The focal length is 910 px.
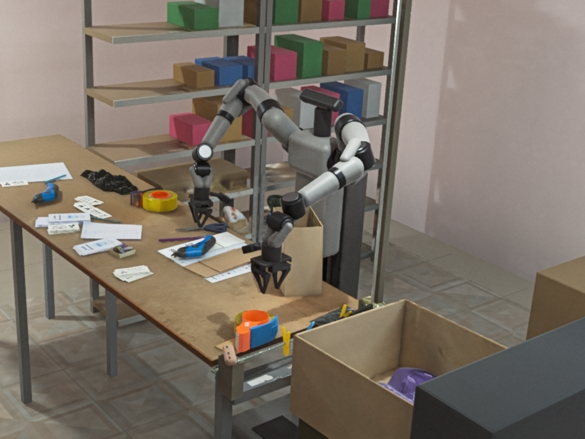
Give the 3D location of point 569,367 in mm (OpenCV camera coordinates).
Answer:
(632, 338, 2075)

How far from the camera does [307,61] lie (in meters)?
4.64

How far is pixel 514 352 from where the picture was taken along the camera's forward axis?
6.988ft

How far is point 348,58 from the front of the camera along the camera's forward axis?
4.84 meters

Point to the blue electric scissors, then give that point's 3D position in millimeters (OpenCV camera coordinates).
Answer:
[207,243], at (-289, 80, 3086)

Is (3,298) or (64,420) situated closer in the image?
(64,420)

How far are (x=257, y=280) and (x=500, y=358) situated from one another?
2.428ft

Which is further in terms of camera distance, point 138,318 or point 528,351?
point 138,318

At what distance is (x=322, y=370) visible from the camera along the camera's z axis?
2361mm

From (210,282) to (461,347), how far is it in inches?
32.20

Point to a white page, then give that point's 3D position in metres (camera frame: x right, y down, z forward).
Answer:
(35, 172), at (-1.070, -0.196, 3.785)

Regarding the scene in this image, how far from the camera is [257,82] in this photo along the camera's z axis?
14.648ft

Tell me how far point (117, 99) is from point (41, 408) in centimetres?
137.5

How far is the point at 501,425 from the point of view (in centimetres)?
183.9

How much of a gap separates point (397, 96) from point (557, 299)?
1458mm

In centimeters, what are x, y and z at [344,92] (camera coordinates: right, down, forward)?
(28.0, -68.7, 492.2)

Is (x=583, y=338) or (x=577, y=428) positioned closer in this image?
(x=577, y=428)

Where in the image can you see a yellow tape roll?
(163,203)

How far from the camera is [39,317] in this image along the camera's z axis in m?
4.55

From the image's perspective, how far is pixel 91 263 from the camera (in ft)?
9.73
